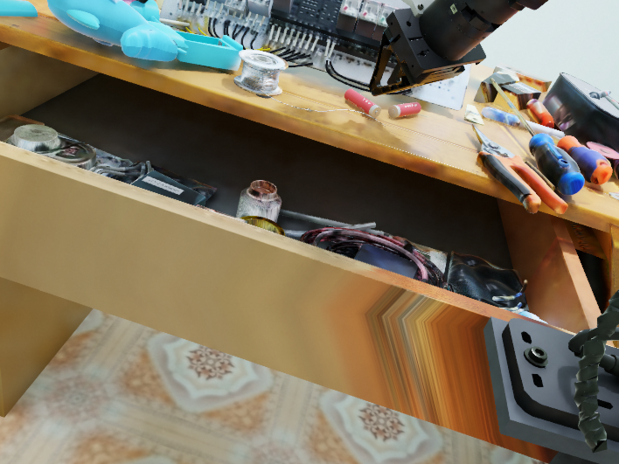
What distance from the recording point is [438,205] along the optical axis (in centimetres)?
80.3

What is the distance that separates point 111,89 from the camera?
0.847 m

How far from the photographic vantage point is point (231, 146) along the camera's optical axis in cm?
79.1

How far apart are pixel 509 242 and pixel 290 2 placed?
0.424m

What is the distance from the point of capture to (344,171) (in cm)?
81.7

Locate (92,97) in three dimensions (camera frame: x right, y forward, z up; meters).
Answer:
(-0.316, 0.808, 0.195)

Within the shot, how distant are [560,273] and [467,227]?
21.1cm

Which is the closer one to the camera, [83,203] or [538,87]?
[83,203]

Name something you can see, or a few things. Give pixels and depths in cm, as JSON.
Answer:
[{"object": "red battery", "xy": [358, 98], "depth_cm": 64.2}, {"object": "blue handled screwdriver", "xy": [566, 183], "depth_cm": 56.7}, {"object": "solder wire spool", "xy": [259, 66], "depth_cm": 58.6}, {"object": "blue toy dolphin", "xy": [108, 10], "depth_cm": 56.9}]

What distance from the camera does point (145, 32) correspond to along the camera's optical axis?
1.788 ft

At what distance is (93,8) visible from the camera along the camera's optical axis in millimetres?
567

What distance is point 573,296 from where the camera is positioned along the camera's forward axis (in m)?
0.523

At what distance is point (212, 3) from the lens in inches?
27.54

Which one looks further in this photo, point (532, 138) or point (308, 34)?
point (308, 34)

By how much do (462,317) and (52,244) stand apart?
36.1cm

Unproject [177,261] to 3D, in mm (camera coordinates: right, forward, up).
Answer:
(-114, 477, -26)

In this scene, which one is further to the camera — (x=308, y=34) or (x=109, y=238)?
(x=308, y=34)

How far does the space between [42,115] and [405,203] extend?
0.500 metres
